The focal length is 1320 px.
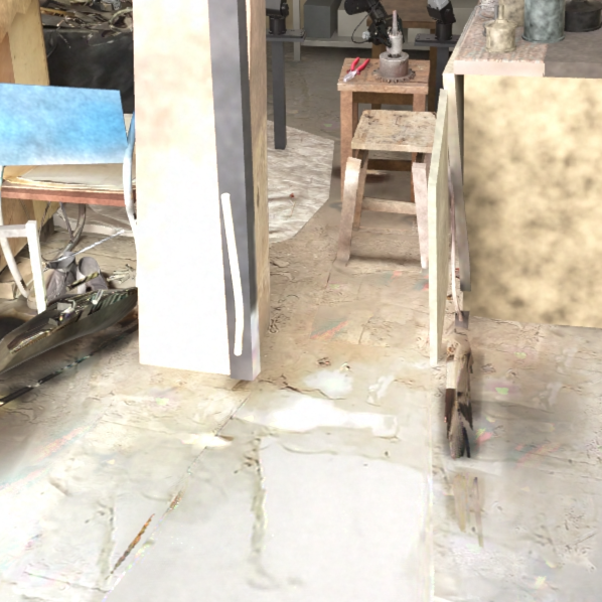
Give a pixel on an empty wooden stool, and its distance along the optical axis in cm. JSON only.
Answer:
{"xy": [375, 128], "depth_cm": 419.1}

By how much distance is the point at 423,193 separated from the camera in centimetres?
412.5

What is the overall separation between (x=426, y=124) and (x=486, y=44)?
0.554 metres

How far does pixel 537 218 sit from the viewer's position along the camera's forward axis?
3818 millimetres

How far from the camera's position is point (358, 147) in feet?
13.434

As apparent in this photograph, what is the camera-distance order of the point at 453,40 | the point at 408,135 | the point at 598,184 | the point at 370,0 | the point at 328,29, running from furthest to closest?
the point at 328,29 > the point at 453,40 > the point at 370,0 > the point at 408,135 > the point at 598,184

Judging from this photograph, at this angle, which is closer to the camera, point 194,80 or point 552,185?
point 194,80

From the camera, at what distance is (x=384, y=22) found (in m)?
4.478

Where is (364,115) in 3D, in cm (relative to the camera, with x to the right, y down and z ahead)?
(20.8, -60.5, 428.8)

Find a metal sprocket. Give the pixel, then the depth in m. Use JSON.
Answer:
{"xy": [392, 73], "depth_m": 4.518}

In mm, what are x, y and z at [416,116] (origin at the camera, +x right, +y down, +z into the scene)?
(374, -600, 4275)

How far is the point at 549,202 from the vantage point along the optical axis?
3.784 metres

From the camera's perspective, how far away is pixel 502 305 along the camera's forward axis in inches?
156.72

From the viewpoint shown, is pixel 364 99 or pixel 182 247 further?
pixel 364 99

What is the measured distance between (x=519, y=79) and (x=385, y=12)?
3.277 feet

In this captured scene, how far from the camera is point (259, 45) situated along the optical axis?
3.495 metres

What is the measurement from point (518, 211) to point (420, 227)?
457mm

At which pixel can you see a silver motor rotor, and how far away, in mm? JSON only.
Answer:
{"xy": [398, 40], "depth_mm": 4475}

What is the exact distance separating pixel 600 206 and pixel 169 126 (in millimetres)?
1246

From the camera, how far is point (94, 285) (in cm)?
404.2
